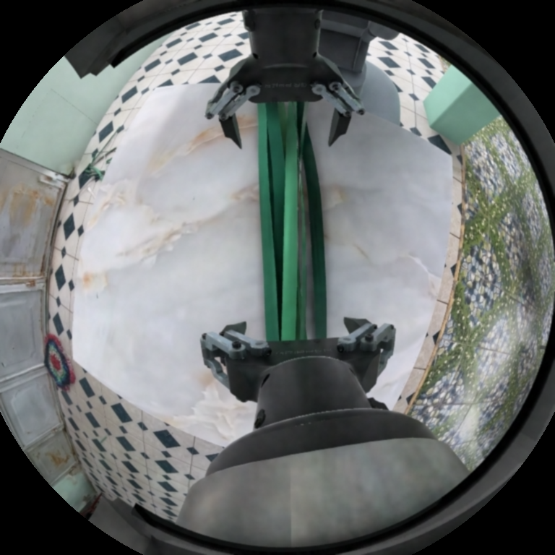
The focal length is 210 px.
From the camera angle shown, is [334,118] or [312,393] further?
[334,118]

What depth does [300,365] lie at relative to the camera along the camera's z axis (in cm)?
8.1

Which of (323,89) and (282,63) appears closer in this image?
(282,63)

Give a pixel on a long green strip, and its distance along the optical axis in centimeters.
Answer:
(261, 128), 24.2 centimeters

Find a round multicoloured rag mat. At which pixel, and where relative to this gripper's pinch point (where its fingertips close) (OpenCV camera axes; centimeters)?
(63, 367), offset (-135.0, 51.3, 51.4)

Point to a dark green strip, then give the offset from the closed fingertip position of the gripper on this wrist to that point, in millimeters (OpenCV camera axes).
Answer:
(303, 289), offset (8, -33, -7)

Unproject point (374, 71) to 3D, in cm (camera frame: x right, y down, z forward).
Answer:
(33.7, -71.3, 43.1)

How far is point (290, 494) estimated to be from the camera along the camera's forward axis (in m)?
0.018

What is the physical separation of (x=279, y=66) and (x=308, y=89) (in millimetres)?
37

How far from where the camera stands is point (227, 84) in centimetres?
11.5

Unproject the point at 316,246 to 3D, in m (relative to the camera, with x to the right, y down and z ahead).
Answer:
(0.047, -0.038, 0.250)

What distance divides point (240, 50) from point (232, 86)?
1.323 meters

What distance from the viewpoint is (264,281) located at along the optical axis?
25.0 centimetres

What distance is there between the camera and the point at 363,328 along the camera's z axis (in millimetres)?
133

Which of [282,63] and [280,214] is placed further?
[280,214]

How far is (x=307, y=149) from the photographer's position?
0.805 feet

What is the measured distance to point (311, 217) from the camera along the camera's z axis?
0.248 meters

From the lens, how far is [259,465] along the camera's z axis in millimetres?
26

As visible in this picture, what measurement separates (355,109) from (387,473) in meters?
0.219

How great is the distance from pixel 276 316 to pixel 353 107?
231 mm
